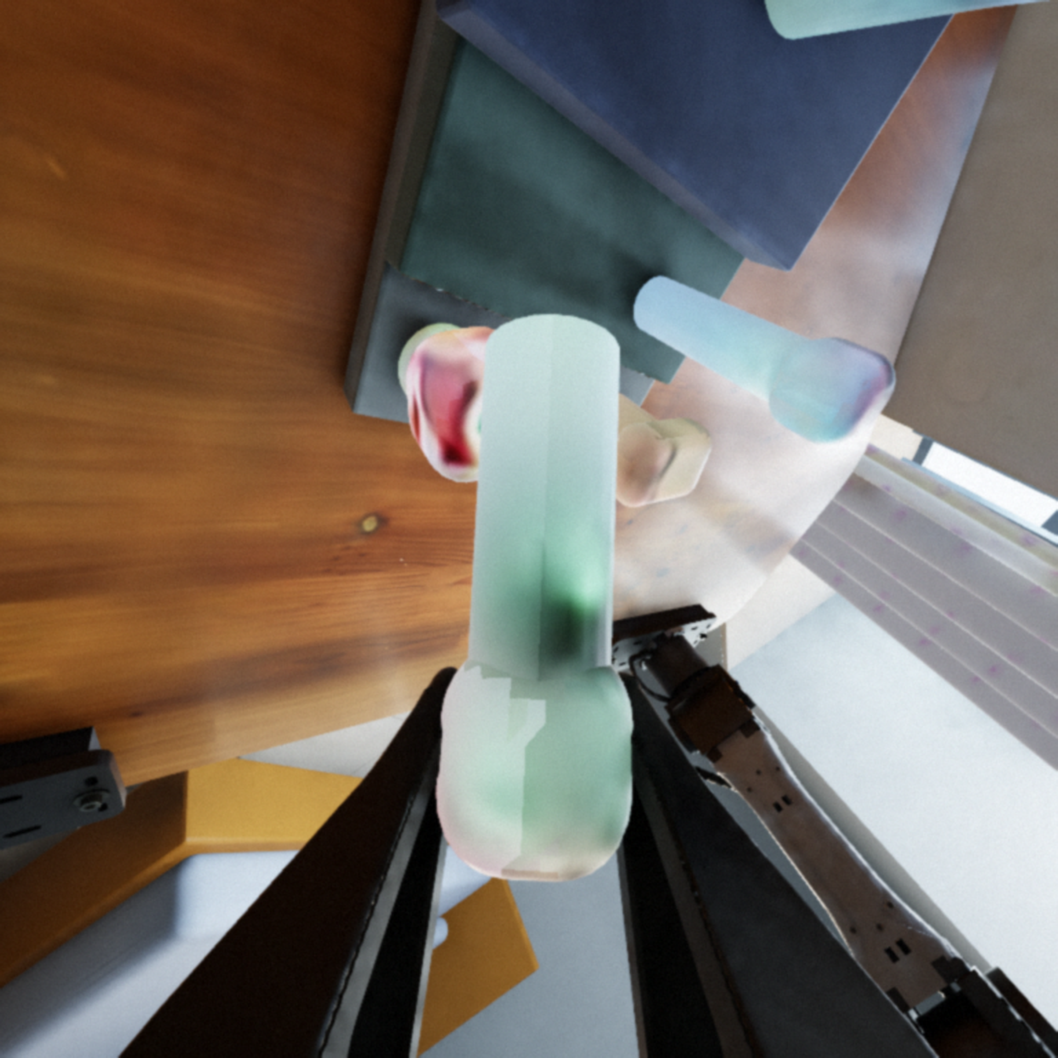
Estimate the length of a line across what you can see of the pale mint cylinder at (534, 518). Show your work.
True size ≈ 9.5 cm
Edge pixels: (534, 315), (534, 880)
Size in pixels = 880 − 315 = 565 px
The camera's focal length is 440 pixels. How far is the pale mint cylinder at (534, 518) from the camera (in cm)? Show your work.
Distance from the camera = focal length × true size ÷ size in pixels = 440 × 9.5 ÷ 565 = 7.4 cm
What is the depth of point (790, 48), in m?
0.141
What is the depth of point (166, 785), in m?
1.286
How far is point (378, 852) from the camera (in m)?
0.055
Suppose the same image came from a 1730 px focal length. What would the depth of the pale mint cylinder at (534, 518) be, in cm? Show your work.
Distance from the camera = focal length × true size ÷ size in pixels = 1730 × 9.5 ÷ 565 = 29.1 cm
